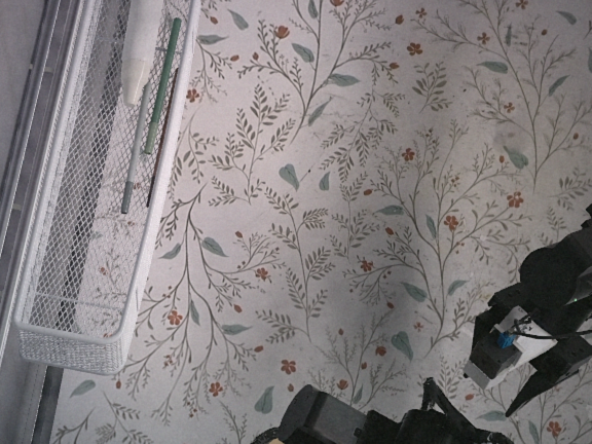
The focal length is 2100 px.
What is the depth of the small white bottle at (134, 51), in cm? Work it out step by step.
Real size ≈ 2.9 cm
Edge pixels: (123, 50), (154, 55)
Apparent size = √((154 − 123)² + (55 − 50)²) = 31 px
Depth = focal length × real size ÷ apparent size = 2100 × 2.9 ÷ 31 = 196.5 cm
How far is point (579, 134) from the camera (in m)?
2.326
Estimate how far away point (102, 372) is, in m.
1.858
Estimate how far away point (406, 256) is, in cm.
227.5
